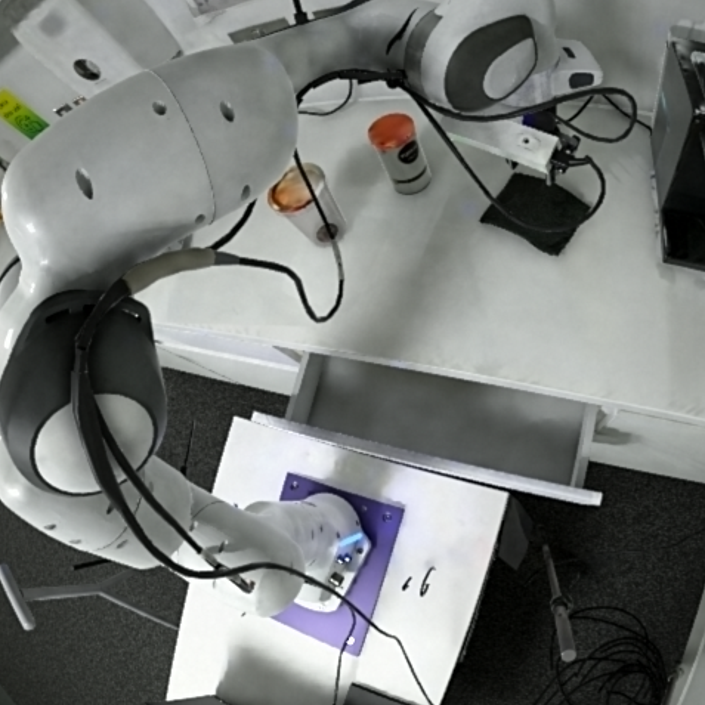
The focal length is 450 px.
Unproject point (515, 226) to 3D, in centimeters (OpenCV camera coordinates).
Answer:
(24.9, -19.8, 65.0)

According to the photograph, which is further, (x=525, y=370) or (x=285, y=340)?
(x=285, y=340)

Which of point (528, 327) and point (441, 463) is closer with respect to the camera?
point (528, 327)

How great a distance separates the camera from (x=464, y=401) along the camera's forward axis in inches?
31.73

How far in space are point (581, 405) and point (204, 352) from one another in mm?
914

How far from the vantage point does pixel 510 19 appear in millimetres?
286

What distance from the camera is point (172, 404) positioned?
1978mm

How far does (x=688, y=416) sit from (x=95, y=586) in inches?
50.99

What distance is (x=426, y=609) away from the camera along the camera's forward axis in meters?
0.694

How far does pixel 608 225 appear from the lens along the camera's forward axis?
0.617m

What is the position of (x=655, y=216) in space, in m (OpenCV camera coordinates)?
(0.482, -0.230, 0.590)

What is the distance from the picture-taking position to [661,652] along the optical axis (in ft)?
3.225

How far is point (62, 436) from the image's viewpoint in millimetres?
182

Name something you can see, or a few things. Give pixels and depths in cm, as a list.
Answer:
- black coffee machine [702,175]: 45.8 cm
- canister [417,176]: 72.0 cm

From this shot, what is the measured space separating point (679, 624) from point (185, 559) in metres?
1.508

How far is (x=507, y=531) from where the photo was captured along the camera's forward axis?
2.895ft

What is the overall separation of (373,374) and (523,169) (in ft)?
1.581

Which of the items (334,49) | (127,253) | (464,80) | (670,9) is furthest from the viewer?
(670,9)
